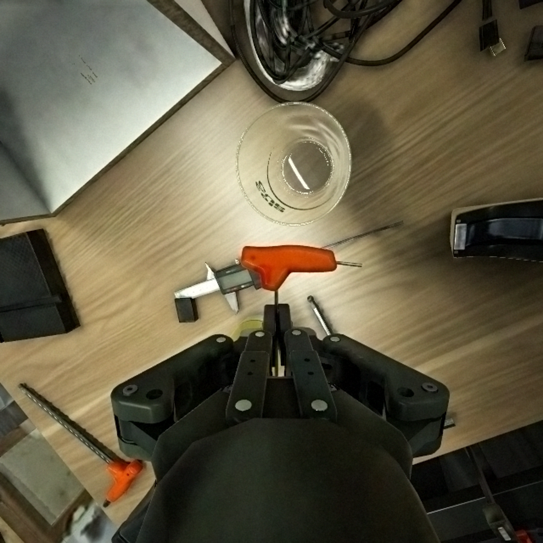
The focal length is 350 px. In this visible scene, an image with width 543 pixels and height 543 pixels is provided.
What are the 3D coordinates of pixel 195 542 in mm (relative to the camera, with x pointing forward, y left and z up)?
(61, 13, -47)

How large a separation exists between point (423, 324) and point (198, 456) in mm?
369

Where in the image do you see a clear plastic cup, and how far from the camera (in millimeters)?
(282, 158), 382 millimeters

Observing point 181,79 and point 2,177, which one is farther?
point 2,177

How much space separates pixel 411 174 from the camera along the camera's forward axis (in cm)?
35.9

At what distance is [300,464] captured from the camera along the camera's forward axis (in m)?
0.071

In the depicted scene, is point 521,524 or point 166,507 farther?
point 521,524

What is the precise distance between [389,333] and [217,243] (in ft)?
0.759

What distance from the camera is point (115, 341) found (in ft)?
1.656

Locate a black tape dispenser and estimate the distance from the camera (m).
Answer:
(479,227), 0.308 m

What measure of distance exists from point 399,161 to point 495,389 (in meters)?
0.279

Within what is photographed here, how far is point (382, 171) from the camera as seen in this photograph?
0.365 meters

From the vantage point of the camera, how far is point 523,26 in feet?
1.008

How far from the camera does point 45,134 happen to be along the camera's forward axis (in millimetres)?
424

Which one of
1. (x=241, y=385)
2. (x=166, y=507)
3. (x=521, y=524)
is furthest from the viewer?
(x=521, y=524)

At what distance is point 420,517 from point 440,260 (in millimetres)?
342

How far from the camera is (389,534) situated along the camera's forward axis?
0.064 meters

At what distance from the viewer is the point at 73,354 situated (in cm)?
53.0

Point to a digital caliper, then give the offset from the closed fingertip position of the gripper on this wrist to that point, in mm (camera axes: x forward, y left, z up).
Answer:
[238, 277], offset (198, 42, 23)

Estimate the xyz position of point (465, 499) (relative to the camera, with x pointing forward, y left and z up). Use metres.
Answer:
(0.416, -0.231, -0.271)
